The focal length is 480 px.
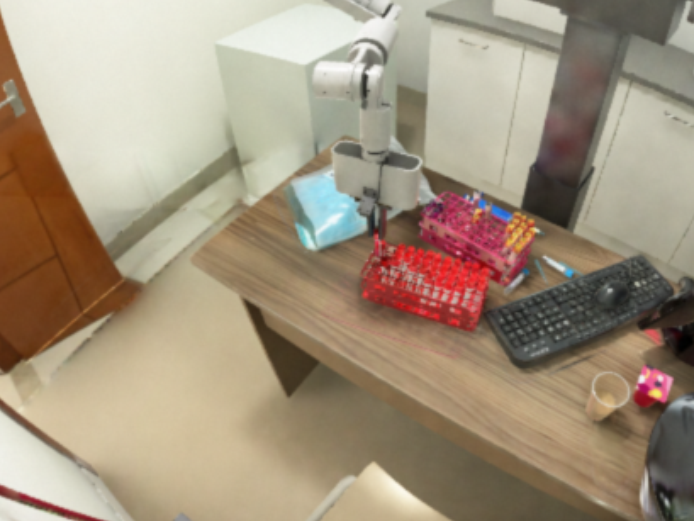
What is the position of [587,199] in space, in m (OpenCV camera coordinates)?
(1.063, -0.286, 1.915)

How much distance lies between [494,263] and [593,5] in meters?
0.58

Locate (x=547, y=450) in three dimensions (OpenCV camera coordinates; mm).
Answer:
(338, 334, 727)

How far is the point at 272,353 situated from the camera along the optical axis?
1.49 m

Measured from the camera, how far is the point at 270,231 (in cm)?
116.1

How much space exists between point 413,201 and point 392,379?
32.8 centimetres

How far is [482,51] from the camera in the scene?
182.2cm

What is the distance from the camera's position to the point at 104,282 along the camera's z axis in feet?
6.87

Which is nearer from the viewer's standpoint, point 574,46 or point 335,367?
point 574,46

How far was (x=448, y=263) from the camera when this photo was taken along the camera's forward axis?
36.68 inches

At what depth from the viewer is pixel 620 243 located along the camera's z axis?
1948mm

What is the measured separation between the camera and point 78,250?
1.91m

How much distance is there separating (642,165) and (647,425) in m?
1.31

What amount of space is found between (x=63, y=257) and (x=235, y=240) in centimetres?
121.5

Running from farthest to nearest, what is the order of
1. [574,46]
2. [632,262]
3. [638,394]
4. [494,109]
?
[494,109], [632,262], [574,46], [638,394]

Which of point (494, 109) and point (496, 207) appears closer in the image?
point (496, 207)

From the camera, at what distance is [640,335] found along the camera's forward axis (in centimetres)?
85.4

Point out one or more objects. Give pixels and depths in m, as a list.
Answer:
- black keyboard [552,311]: 0.893 m
- pink tube rack [481,260]: 0.989 m
- dark grey helmet [693,504]: 0.464 m
